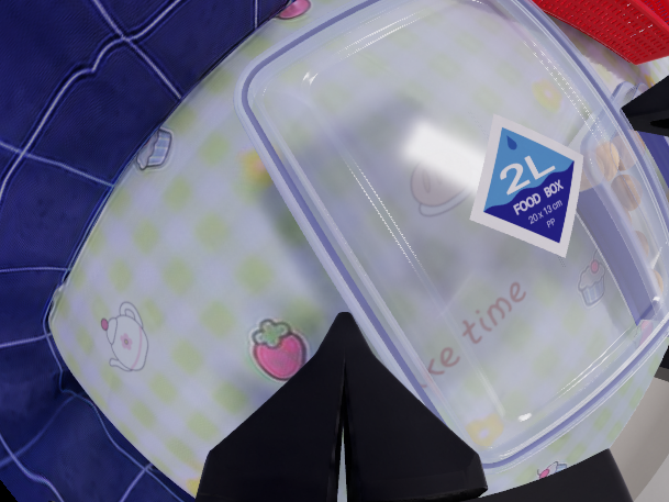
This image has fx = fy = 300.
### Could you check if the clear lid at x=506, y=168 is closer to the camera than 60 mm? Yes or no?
No

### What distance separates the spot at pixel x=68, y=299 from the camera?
220 mm

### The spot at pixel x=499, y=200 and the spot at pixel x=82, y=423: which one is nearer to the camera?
The spot at pixel x=499, y=200

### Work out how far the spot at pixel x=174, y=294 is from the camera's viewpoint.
214 mm

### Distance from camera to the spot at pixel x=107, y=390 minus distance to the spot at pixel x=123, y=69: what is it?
85 mm

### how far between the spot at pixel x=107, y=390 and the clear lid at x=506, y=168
358 mm

